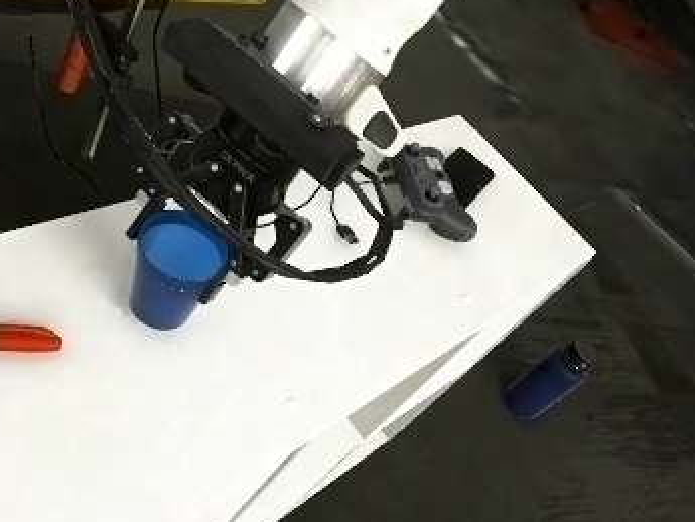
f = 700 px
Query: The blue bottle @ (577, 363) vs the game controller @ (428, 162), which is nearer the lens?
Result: The game controller.
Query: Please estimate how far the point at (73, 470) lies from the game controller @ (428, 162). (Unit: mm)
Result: 580 millimeters.
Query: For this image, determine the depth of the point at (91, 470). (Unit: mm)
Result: 501 millimeters.
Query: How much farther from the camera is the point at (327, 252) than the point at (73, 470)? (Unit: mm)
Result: 282 millimeters.
